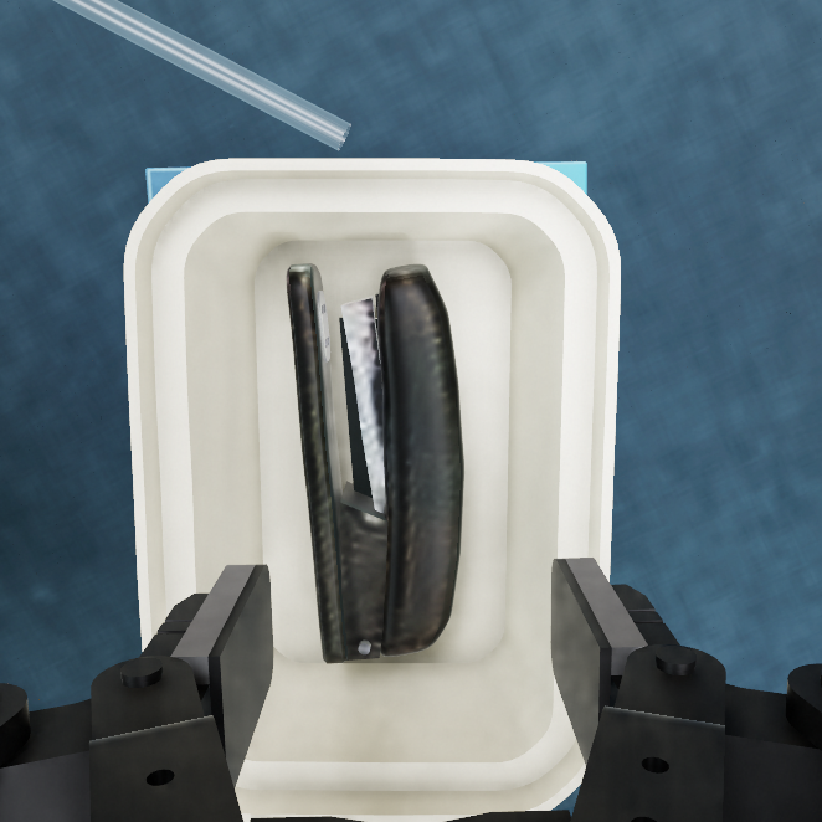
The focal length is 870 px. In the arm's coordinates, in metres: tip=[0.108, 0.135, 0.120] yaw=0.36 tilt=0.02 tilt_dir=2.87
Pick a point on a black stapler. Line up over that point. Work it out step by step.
Black stapler: at (406, 541)
Going straight down, the gripper lands at: (416, 472)
Gap right in the picture ≈ -0.003 m
Gap up in the picture ≈ -0.021 m
Picture right, in the arm's axes = (cos(yaw), sin(yaw)) = (cos(0.36), sin(0.36)) = (0.936, 0.352)
Picture up, in the arm's axes = (-sin(yaw), cos(yaw)) = (-0.352, 0.936)
Move = gap right × picture right + gap up × picture up = -0.003 × (0.936, 0.352) + (-0.021) × (-0.352, 0.936) = (0.005, -0.021) m
New position = tip + move = (0.108, 0.135) + (0.005, -0.021) = (0.113, 0.114) m
Distance to move = √(0.005² + (-0.021)²) = 0.022 m
Lined up before the move (within 0.02 m)? 0.022 ≥ 0.02, so no
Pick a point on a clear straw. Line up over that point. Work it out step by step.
Clear straw: at (248, 90)
Going straight down, the gripper lands at: (416, 472)
Gap right in the picture ≈ -0.057 m
Gap up in the picture ≈ 0.120 m
Picture right, in the arm's axes = (cos(yaw), sin(yaw)) = (cos(0.36), sin(0.36)) = (0.936, 0.352)
Picture up, in the arm's axes = (-sin(yaw), cos(yaw)) = (-0.352, 0.936)
Move = gap right × picture right + gap up × picture up = -0.057 × (0.936, 0.352) + 0.120 × (-0.352, 0.936) = (-0.096, 0.092) m
New position = tip + move = (0.108, 0.135) + (-0.096, 0.092) = (0.012, 0.227) m
Distance to move = √((-0.096)² + 0.092²) = 0.133 m
Lined up before the move (within 0.02 m)? 0.133 ≥ 0.02, so no
